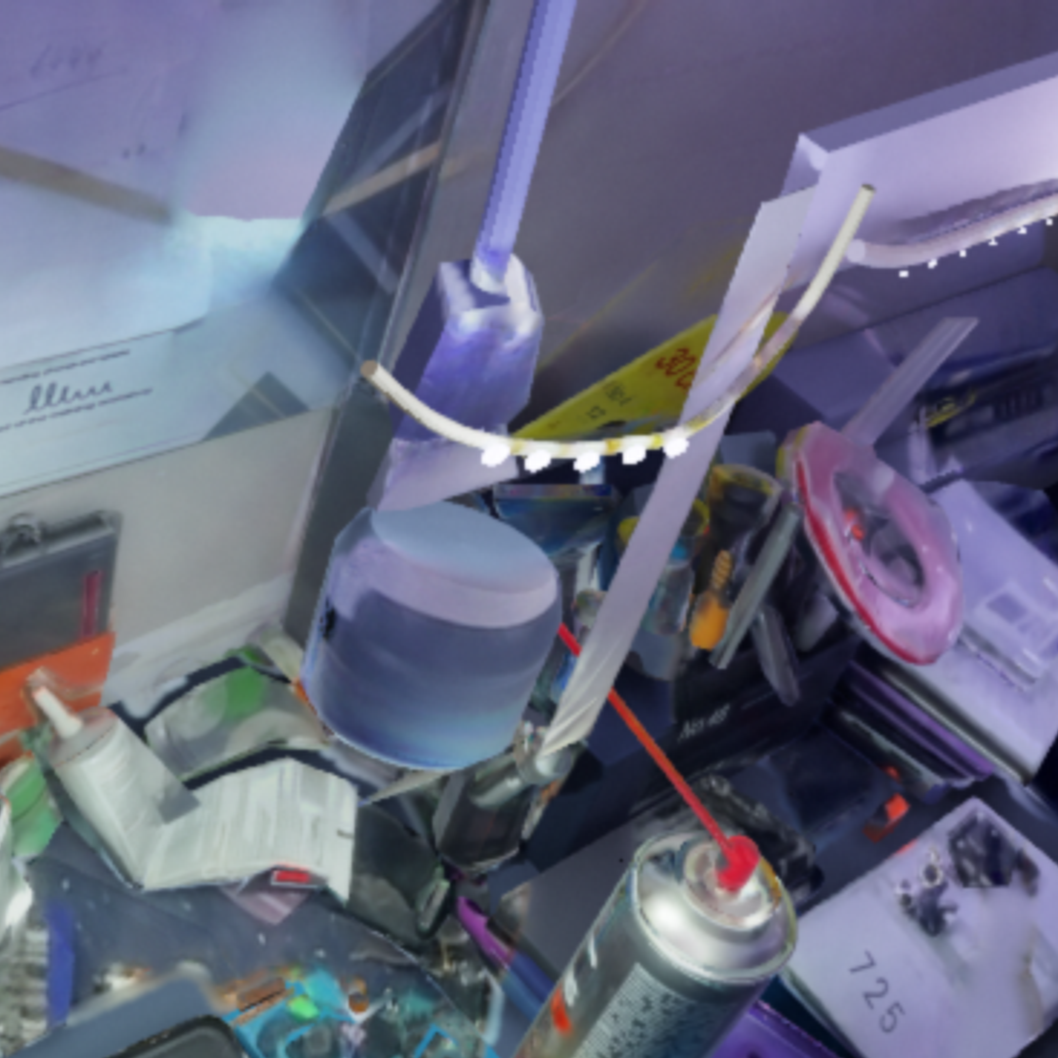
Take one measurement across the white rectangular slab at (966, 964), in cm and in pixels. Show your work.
True size ≈ 9.9 cm
Endpoints: (871, 869), (1037, 1036)
Size in the image = sqrt((1037 - 871)^2 + (1036 - 869)^2) = 235 px
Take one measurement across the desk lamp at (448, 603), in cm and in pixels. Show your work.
True size ≈ 5.4 cm
Endpoints: (329, 559), (552, 641)
Size in the image = sqrt((552 - 329)^2 + (641 - 559)^2) = 238 px
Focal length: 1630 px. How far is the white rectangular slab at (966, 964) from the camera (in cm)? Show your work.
Depth = focal length * true size / size in the image = 1630 * 9.9 / 235 = 68.7 cm
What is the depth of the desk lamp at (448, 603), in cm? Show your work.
Depth = focal length * true size / size in the image = 1630 * 5.4 / 238 = 37.0 cm
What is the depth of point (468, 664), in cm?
36.2
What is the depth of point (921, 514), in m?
0.732
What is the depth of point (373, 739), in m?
0.372
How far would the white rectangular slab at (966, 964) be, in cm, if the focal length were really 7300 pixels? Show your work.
Depth = focal length * true size / size in the image = 7300 * 9.9 / 235 = 307.5 cm
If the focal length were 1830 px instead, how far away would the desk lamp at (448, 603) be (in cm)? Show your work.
Depth = focal length * true size / size in the image = 1830 * 5.4 / 238 = 41.5 cm
